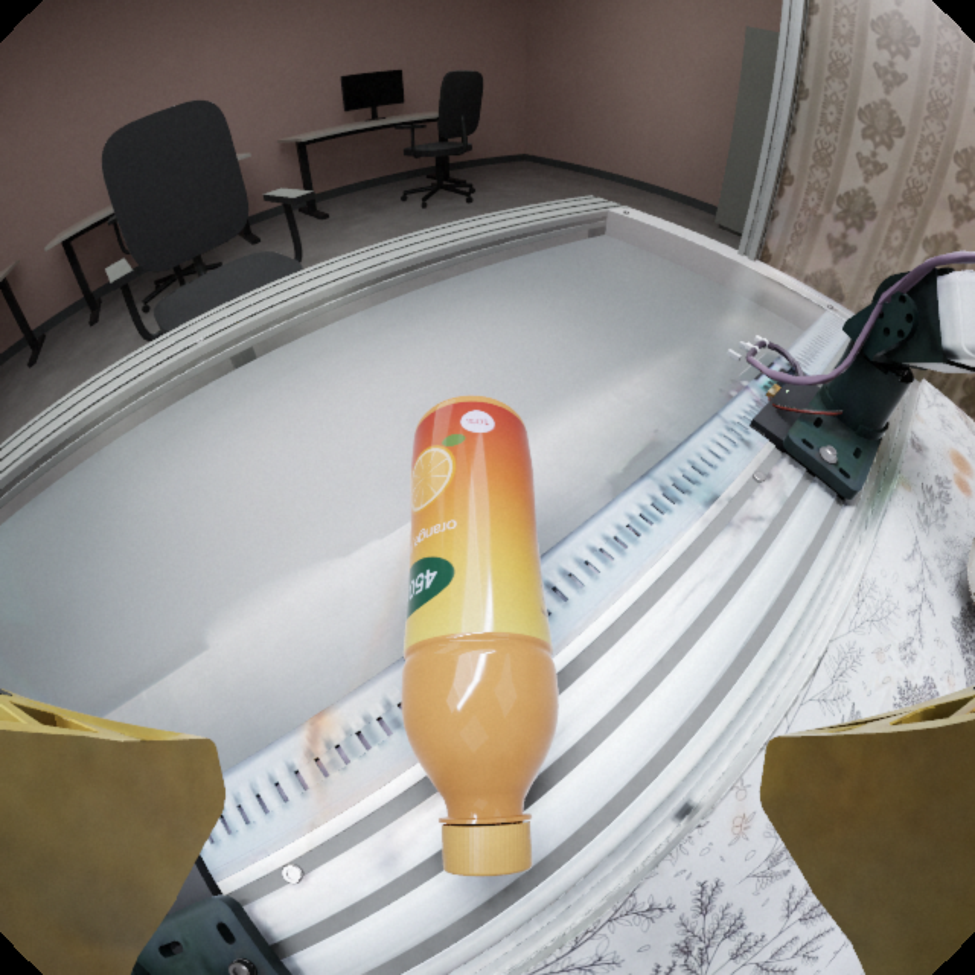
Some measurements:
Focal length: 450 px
The in-plane displacement between the gripper axis and the spot at (291, 962) amounts to 84 millimetres to the left and 147 millimetres down.
Aligning the TCP with the spot at (552, 727) requires a shift to the right.
The TCP must translate sideways to align with the spot at (374, 887), by 48 millimetres to the left.
In camera coordinates, the spot at (552, 727) has a depth of 141 millimetres.
For the fingers to point right at the orange juice bottle at (497, 622), the wrist-cam view says move up.
The fingertips would come level with the orange juice bottle at (497, 622) after a forward move of 91 millimetres.
